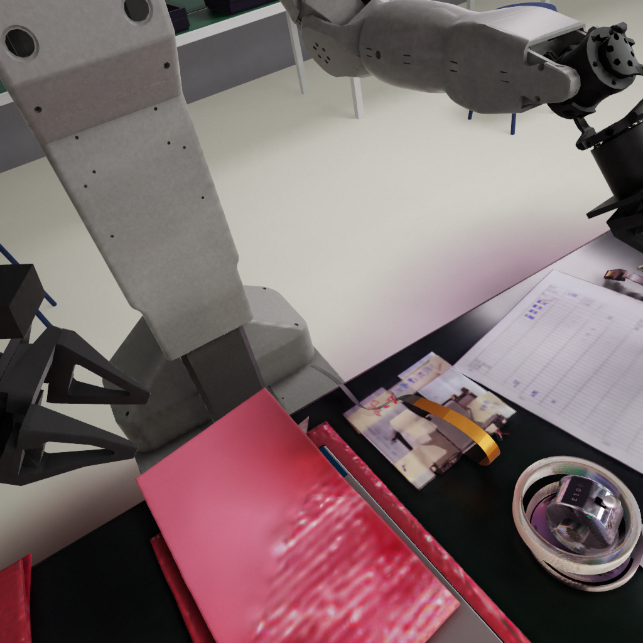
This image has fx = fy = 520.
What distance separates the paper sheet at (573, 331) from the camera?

roughly 57.3 cm

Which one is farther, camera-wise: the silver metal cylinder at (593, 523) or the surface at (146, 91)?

the surface at (146, 91)

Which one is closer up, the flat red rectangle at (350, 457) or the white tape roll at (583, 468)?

the white tape roll

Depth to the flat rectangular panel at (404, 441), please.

roughly 50.6 cm

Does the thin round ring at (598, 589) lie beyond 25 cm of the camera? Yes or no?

yes

